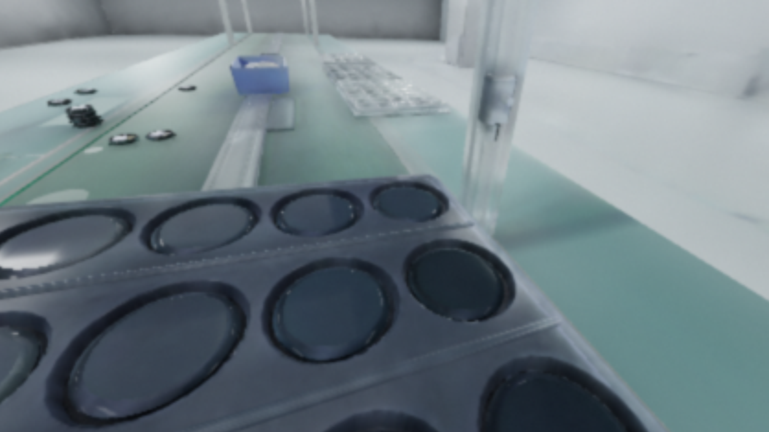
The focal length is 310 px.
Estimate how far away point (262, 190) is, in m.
0.190
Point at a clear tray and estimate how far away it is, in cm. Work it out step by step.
Location: (361, 96)
Edges: (344, 100), (435, 97)
Size in the image = √((435 − 344)² + (100 − 97)²) = 91 px
Physical size ≈ 27.6 cm
Depth = focal length × physical size / size in the image = 310 × 27.6 / 91 = 94.0 cm
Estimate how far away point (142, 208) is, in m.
0.162
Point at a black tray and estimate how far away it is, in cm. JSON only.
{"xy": [289, 418], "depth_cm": 8.5}
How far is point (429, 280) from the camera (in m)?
0.138
